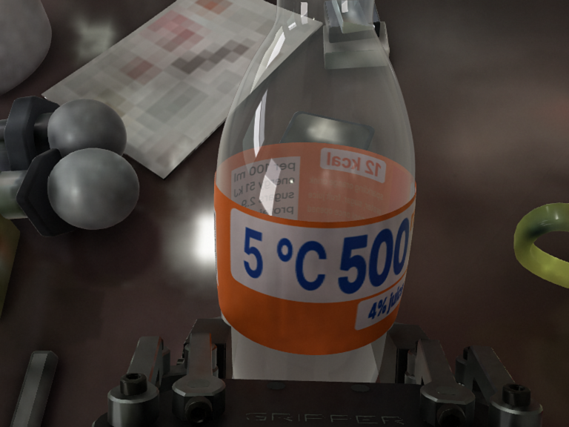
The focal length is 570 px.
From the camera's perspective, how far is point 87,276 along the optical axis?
383mm

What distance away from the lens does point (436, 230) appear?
381 millimetres

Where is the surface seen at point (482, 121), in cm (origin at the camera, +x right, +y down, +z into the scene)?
(15.1, -7.0, 43.4)

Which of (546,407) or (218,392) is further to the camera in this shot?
(546,407)

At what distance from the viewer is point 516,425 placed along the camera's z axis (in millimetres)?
111

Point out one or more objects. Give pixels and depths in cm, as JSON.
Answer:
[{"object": "grey bar", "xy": [32, 407], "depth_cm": 32.1}, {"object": "pale yellow cup", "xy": [553, 266], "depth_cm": 30.9}, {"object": "grey ball-ended rod", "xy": [55, 185], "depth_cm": 36.1}]

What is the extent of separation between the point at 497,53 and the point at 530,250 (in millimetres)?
240

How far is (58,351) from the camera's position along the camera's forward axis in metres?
0.35

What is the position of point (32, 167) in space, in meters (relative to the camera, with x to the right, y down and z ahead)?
(-0.160, -0.029, 0.363)

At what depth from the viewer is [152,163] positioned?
432mm

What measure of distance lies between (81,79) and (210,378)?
0.43 m

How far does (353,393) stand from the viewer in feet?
0.43

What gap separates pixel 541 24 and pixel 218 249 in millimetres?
432

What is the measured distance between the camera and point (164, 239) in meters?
0.40

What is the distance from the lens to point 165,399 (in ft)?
0.41

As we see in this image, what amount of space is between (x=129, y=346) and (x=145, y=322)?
0.057ft

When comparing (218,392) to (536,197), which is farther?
(536,197)

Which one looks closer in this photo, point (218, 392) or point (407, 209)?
point (218, 392)
